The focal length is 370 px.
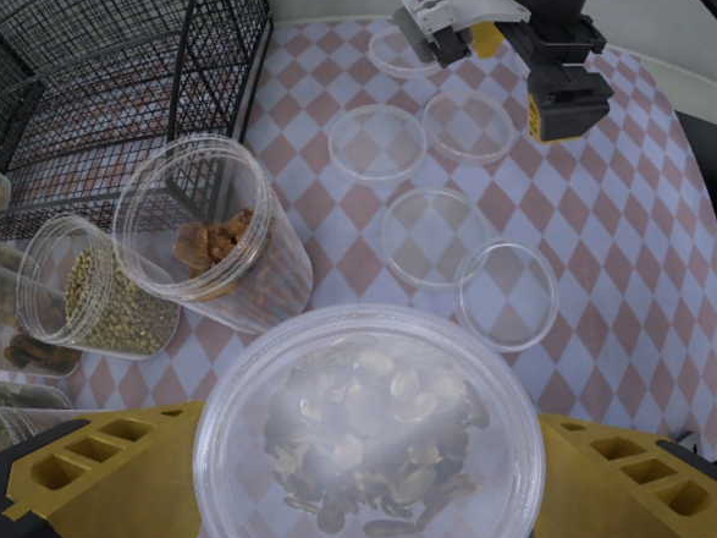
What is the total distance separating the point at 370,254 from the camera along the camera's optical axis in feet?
0.93

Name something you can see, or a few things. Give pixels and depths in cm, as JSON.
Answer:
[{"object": "clear plastic lid", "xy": [352, 396], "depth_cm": 7.8}, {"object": "black wire rack", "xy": [106, 196], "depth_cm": 21.4}]

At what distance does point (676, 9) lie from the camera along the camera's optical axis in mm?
264

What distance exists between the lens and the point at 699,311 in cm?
25.0

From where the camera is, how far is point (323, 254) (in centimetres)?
28.7

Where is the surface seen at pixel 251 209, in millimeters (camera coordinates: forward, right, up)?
(228, -69, 38)

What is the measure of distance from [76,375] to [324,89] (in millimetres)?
367

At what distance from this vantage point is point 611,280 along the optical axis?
26.6cm

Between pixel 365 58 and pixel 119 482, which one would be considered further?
pixel 365 58

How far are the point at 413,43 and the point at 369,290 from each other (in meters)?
0.18

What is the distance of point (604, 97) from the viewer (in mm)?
191

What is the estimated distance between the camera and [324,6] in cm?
36.3

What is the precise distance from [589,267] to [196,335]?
32.9 cm

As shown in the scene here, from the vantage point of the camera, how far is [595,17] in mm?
324

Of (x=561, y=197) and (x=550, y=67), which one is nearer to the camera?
(x=550, y=67)

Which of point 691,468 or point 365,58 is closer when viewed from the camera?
point 691,468

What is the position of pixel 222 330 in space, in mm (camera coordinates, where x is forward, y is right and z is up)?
(272, -106, -48)

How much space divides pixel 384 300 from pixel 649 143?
1.147 ft
